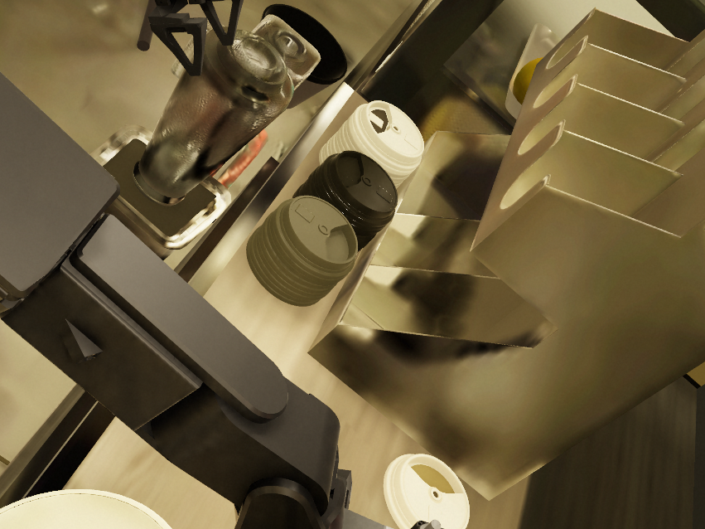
How distant is the nested lid at (311, 215) from the black lid at (362, 206)? A rough figure will do.
7 centimetres
What's the z-distance of the white lid at (406, 143) from the camera? A rough figure will do.
113 centimetres
how much further back is the nested lid at (311, 215) compared to the surface at (275, 380)
A rough figure will do.
38 centimetres
What's the z-distance of the black lid at (362, 206) from the camera? A rough figure will do.
103 centimetres
is the surface at (305, 288) closer than 50 centimetres to the camera
No
